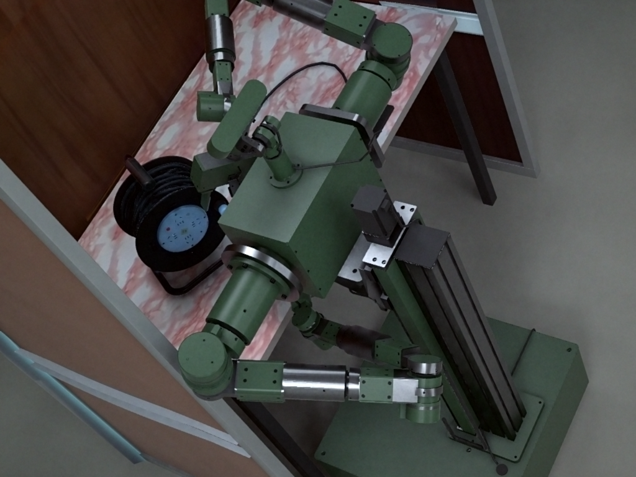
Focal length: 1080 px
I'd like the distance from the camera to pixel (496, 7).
approximately 3.72 meters

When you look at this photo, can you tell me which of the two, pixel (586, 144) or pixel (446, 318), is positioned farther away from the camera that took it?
pixel (586, 144)

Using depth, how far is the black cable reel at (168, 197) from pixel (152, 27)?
approximately 0.68 meters

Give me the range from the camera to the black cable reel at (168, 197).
approximately 2.32 meters

